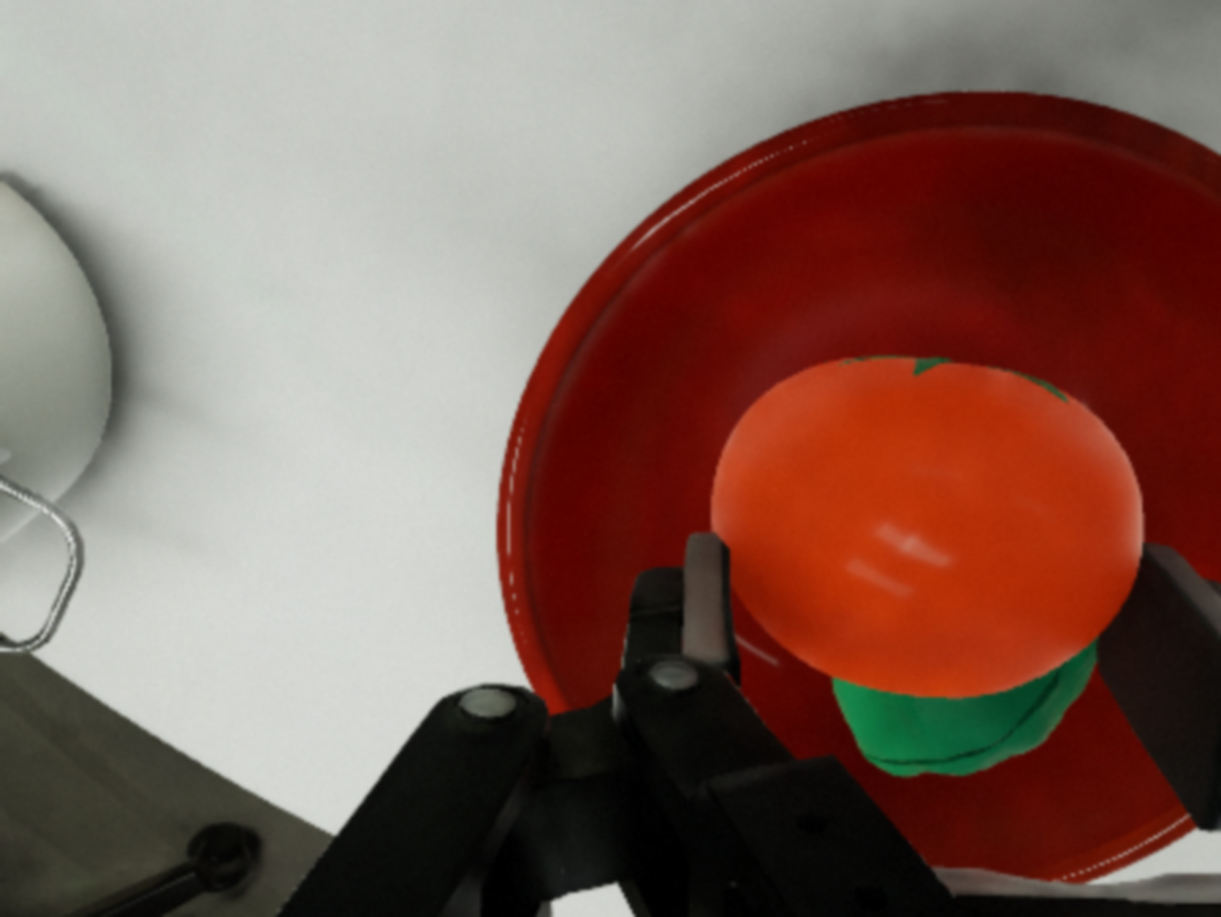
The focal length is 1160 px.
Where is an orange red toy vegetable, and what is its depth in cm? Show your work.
Pixel: (942, 533)
Edges: (714, 526), (1142, 526)
Span in pixels = 1142 − 714 = 428 px
Physical span ≈ 5.4 cm
Distance = focal length × physical span ÷ span in pixels = 1160 × 5.4 ÷ 428 = 14.6 cm
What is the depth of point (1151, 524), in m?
0.25
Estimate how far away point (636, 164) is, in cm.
23.5
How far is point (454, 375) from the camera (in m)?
0.25
